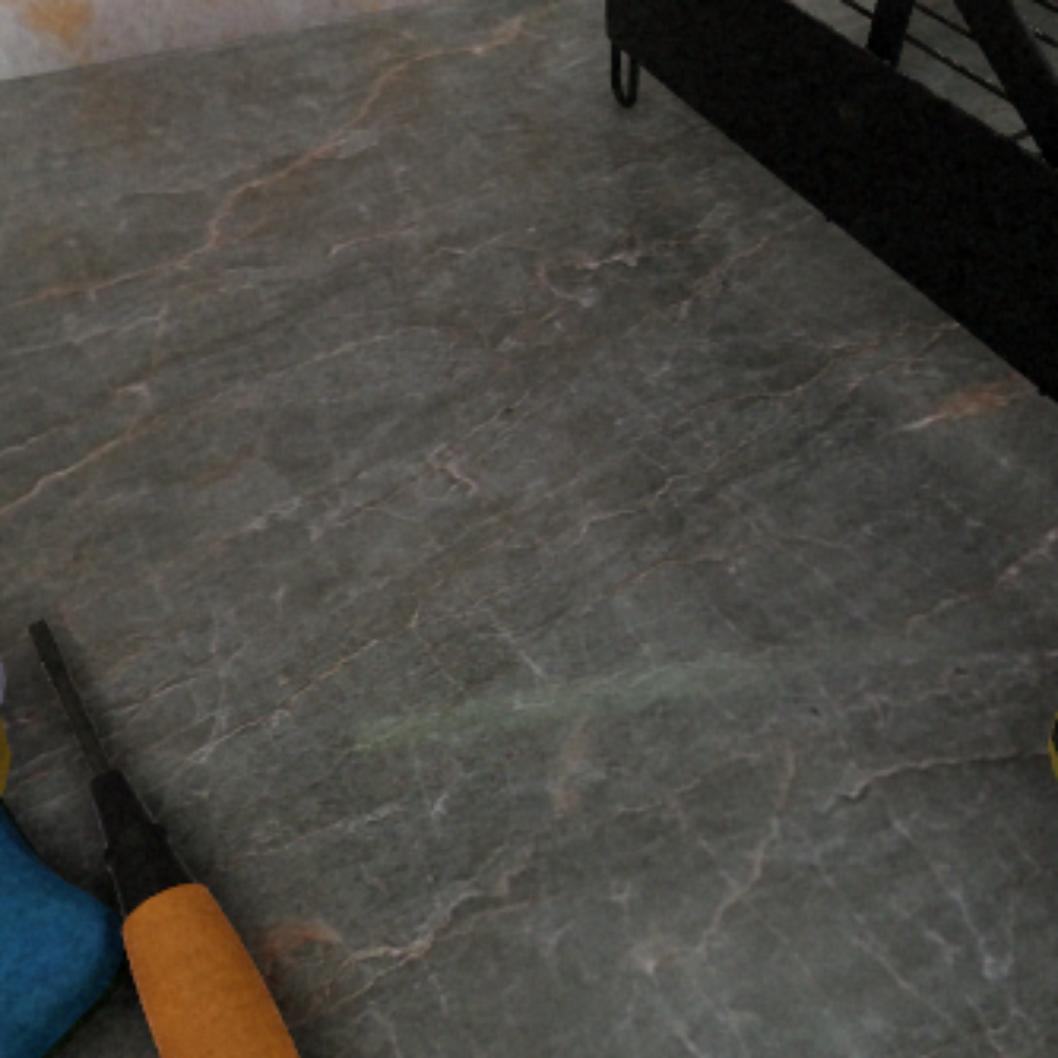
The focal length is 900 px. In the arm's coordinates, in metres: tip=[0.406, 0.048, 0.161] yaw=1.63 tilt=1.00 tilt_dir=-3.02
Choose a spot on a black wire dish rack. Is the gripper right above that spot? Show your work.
Black wire dish rack: pixel (1043, 235)
Where the gripper would land: (588, 979)
Offset right in the picture ≈ 0.114 m
Offset up in the picture ≈ 0.150 m
Picture right, in the arm's axes = (cos(yaw), sin(yaw)) = (cos(1.63), sin(1.63)) = (-0.059, 0.998)
Picture up, in the arm's axes = (-sin(yaw), cos(yaw)) = (-0.998, -0.059)
Move = offset right × picture right + offset up × picture up = 0.114 × (-0.059, 0.998) + 0.150 × (-0.998, -0.059) = (-0.156, 0.105) m
Goal = tip + move = (0.406, 0.048) + (-0.156, 0.105) = (0.250, 0.153) m
Distance to move = √((-0.156)² + 0.105²) = 0.188 m
Lined up (within 0.02 m)? 0.188 ≥ 0.02, so no
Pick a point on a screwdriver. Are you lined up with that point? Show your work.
Screwdriver: pixel (210, 1037)
Where the gripper would land: (588, 979)
Offset right in the picture ≈ -0.071 m
Offset up in the picture ≈ -0.014 m
Picture right, in the arm's axes = (cos(yaw), sin(yaw)) = (cos(1.63), sin(1.63)) = (-0.059, 0.998)
Picture up, in the arm's axes = (-sin(yaw), cos(yaw)) = (-0.998, -0.059)
Move = offset right × picture right + offset up × picture up = -0.071 × (-0.059, 0.998) + (-0.014) × (-0.998, -0.059) = (0.018, -0.070) m
Goal = tip + move = (0.406, 0.048) + (0.018, -0.070) = (0.424, -0.022) m
Distance to move = √(0.018² + (-0.070)²) = 0.072 m
Lined up (within 0.02 m)? 0.072 ≥ 0.02, so no
